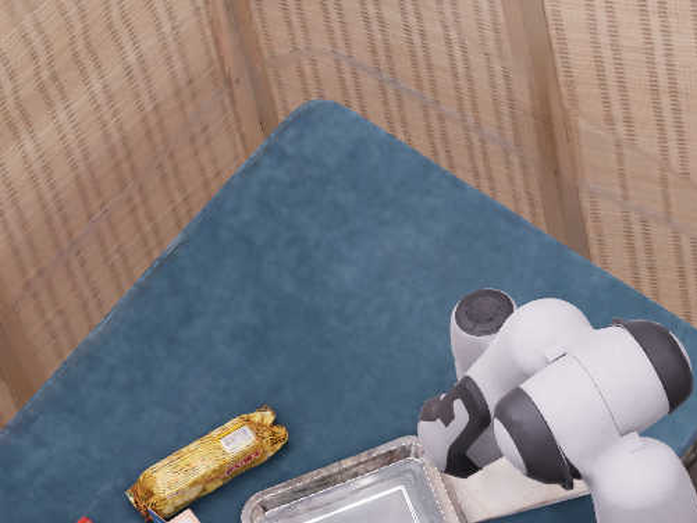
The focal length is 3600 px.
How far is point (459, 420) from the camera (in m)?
4.01
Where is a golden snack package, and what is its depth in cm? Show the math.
Location: (219, 465)
Endpoints: (136, 506), (272, 425)
Size in the image = sqrt((272 - 136)**2 + (506 - 425)**2) = 158 px
Real size ~ 19.7 cm
Distance from the camera = focal length * real size / size in the image = 3600 * 19.7 / 158 = 448.9 cm
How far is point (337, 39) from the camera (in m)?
4.92
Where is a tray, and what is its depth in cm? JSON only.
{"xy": [399, 493], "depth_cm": 444.1}
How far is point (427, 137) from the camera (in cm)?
503.6
